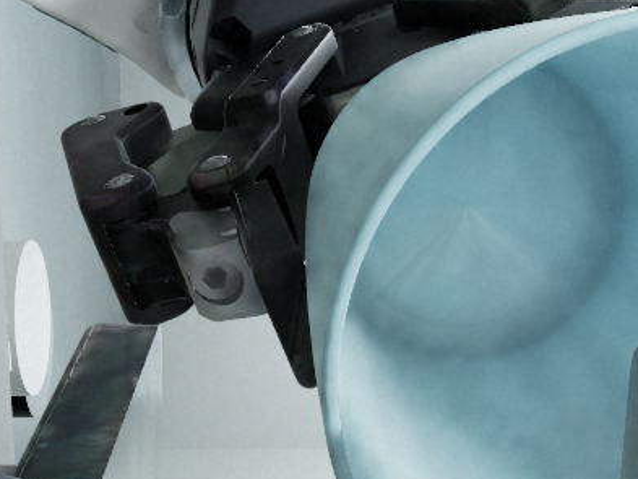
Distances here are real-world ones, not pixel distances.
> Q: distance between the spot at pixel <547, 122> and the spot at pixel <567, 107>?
About 0.4 centimeters.
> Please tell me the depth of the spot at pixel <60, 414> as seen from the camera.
That's 9.0 centimeters.
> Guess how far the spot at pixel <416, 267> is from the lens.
Around 20.0 centimeters.
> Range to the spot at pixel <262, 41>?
That's 27.0 centimeters.
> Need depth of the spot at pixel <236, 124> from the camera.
21.7 centimeters, roughly.
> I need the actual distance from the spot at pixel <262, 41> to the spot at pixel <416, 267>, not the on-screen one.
Looks like 9.2 centimeters.
